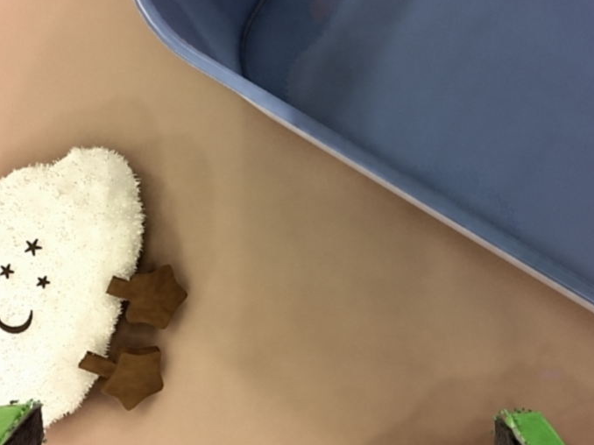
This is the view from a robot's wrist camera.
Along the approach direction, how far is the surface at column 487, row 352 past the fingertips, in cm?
8.9
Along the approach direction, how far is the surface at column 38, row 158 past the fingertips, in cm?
12.9
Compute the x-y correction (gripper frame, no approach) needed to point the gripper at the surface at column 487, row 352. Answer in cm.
6.9 right and 1.8 down
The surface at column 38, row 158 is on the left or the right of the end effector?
left
